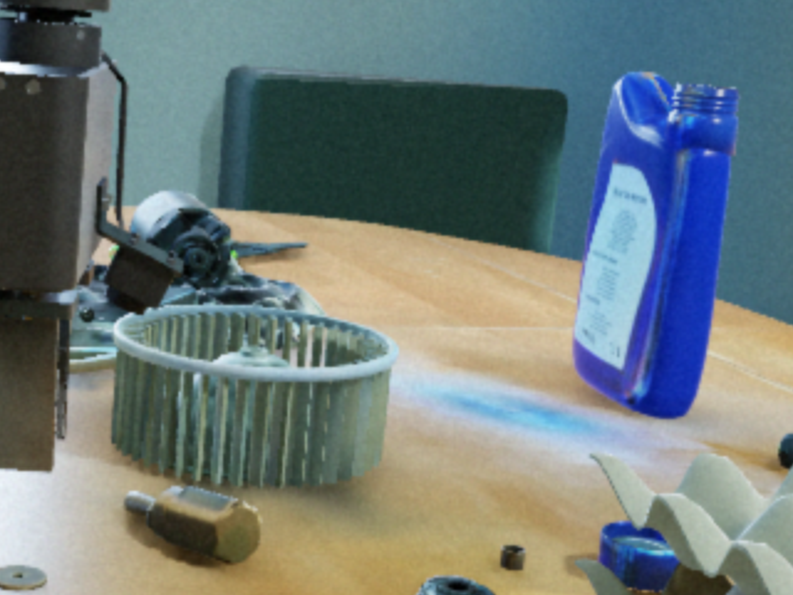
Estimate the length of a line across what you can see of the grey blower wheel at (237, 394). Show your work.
Physical size ≈ 14.1 cm
Opposite edges: (114, 382), (386, 409)
Size in pixels = √((386 - 114)² + (409 - 382)²) = 273 px
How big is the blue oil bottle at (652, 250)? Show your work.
Physical size ≈ 20.0 cm
Opposite edges: (631, 408), (674, 89)
Size in pixels = √((674 - 631)² + (408 - 89)²) = 322 px
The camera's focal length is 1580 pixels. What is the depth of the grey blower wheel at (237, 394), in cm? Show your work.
Depth = focal length × physical size / size in pixels = 1580 × 14.1 / 273 = 81.6 cm
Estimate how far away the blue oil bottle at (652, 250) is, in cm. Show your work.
Depth = focal length × physical size / size in pixels = 1580 × 20.0 / 322 = 98.1 cm
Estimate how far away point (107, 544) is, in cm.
69.4
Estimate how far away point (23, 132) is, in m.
0.524
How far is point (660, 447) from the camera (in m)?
0.936
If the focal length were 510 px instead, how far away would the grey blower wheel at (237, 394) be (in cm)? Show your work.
Depth = focal length × physical size / size in pixels = 510 × 14.1 / 273 = 26.3 cm
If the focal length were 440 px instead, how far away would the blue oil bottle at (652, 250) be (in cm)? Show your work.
Depth = focal length × physical size / size in pixels = 440 × 20.0 / 322 = 27.3 cm
